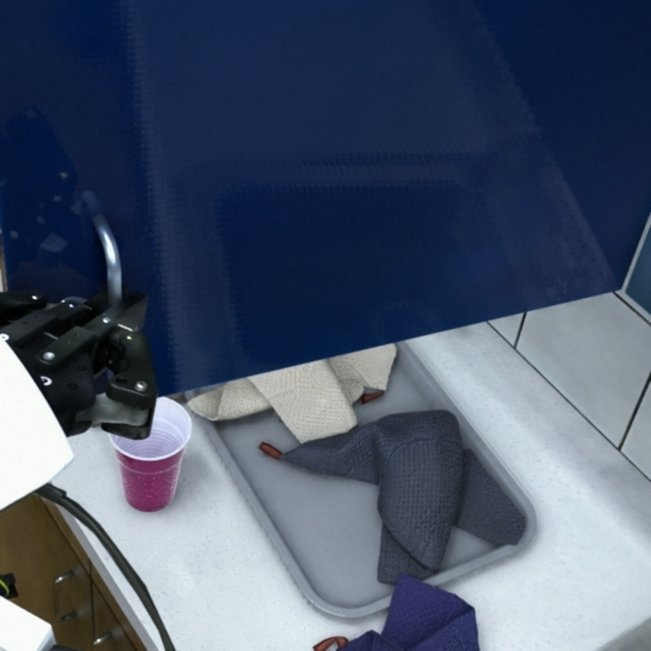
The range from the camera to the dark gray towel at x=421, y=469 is one hundred forty centimetres.
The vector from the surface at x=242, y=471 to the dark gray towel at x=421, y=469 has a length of twenty-one centimetres.
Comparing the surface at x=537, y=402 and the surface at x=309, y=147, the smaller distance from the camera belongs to the surface at x=309, y=147.
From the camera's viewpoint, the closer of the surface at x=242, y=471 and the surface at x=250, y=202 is the surface at x=250, y=202.
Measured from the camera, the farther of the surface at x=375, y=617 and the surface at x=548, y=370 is the surface at x=548, y=370.
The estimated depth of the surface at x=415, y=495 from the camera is one hundred thirty-nine centimetres.
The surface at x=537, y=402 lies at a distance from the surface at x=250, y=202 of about ninety-seven centimetres.
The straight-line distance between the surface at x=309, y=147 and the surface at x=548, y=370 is ninety-nine centimetres.
